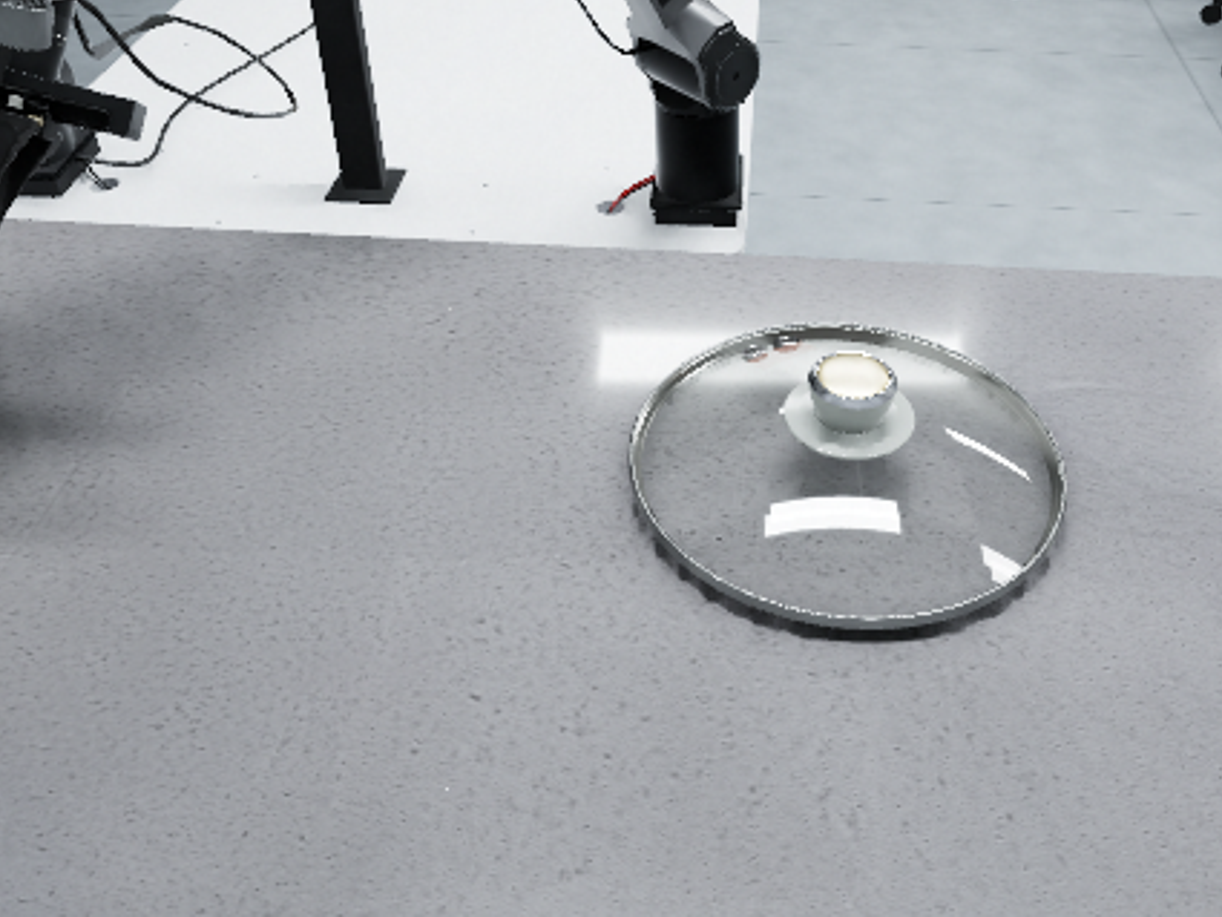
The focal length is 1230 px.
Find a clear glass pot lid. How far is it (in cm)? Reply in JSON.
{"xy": [809, 472], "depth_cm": 61.8}
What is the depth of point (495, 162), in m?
1.15
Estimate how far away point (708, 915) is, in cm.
46.7
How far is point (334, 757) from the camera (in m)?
0.52
